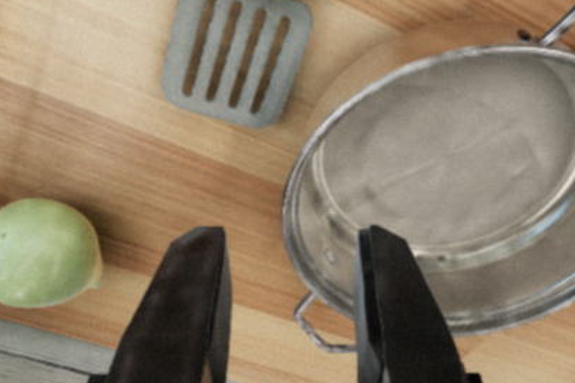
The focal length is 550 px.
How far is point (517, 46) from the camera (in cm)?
11.3
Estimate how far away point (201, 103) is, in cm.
14.9
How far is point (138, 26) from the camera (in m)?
0.14
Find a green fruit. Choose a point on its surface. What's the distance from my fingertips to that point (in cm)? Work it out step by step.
Where the fingertips would meet: pixel (292, 257), depth ≈ 13.2 cm
Green fruit: pixel (60, 247), depth ≈ 15.6 cm
Ahead = object depth - fingertip depth = 15.6 - 13.2 = 2.4 cm
Right of the fingertips ≈ -6.6 cm
Down from the fingertips ≈ 0.0 cm
Straight-line distance = √(ahead² + right² + down²) = √(2.4² + (-6.6)² + 0.0²) = 7.0 cm
